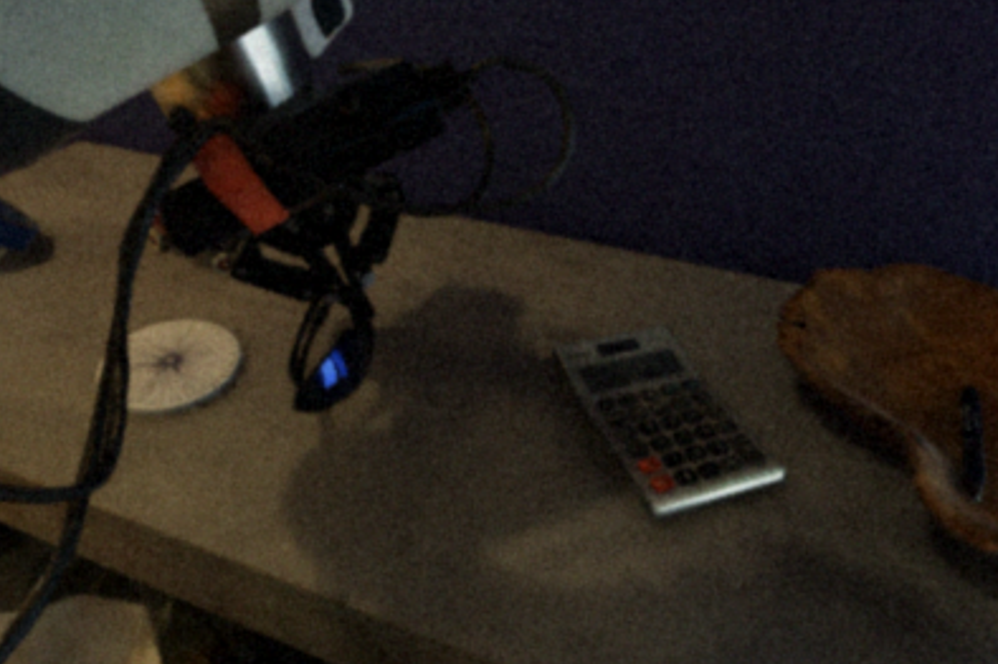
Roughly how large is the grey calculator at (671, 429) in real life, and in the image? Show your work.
Actual size ~ 14.3 cm
Edges: (606, 337), (724, 503)
Apparent size = sqrt((724 - 606)**2 + (503 - 337)**2) = 204 px
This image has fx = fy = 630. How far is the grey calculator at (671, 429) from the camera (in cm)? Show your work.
Depth = focal length * actual size / apparent size = 630 * 14.3 / 204 = 44.2 cm
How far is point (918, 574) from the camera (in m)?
0.365
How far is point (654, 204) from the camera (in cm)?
62.6
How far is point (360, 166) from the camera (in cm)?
30.2
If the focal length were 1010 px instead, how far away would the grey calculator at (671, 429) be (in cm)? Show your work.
Depth = focal length * actual size / apparent size = 1010 * 14.3 / 204 = 70.8 cm
